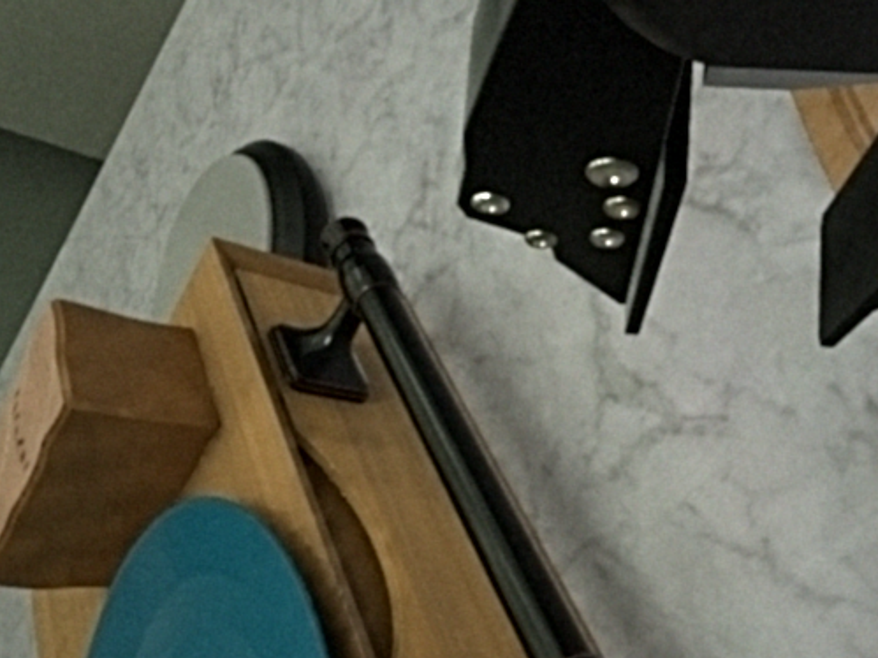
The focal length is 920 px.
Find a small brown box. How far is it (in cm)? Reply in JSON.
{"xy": [80, 396], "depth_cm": 39.6}
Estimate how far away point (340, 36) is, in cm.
67.8
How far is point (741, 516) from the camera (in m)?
0.369
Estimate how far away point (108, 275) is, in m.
0.989
